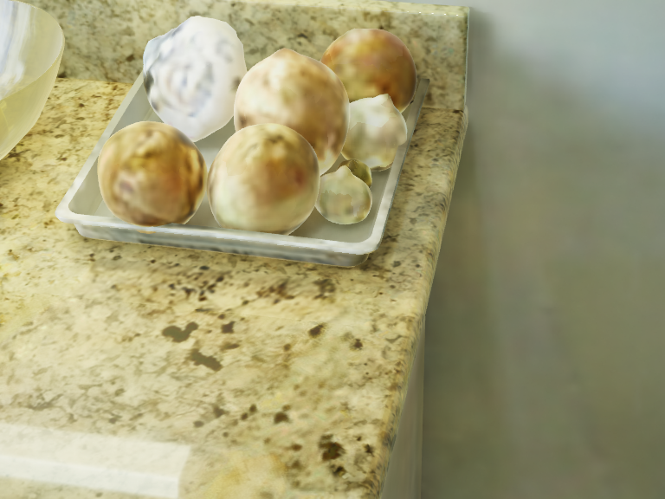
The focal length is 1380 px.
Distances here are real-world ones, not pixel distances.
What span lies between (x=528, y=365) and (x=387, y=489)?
28.6cm

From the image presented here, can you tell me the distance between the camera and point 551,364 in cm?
150.9

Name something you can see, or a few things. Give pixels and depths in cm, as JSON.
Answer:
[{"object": "golden-brown round food", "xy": [169, 165], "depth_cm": 110.6}, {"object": "garlic", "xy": [332, 199], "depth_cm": 114.4}]

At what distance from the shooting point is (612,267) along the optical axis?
1.420 meters

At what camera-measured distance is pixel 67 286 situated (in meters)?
1.108

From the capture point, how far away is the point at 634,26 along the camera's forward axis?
1264 mm

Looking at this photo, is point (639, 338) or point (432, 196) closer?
point (432, 196)

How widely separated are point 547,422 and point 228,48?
0.604 meters

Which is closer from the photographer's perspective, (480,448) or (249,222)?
(249,222)

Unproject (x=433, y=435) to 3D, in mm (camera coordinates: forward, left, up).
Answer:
(1603, -118, -216)

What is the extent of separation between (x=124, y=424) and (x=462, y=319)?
60.0 cm

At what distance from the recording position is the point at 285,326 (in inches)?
41.74

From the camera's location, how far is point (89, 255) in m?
1.141

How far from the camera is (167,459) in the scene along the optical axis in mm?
943

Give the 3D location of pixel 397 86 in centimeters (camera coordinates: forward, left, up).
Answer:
(124.7, -5.9, 14.8)

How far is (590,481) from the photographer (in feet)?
5.238

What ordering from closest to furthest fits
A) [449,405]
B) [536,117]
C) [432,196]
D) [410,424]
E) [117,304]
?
[117,304], [432,196], [536,117], [410,424], [449,405]

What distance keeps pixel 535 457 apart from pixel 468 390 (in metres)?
0.122
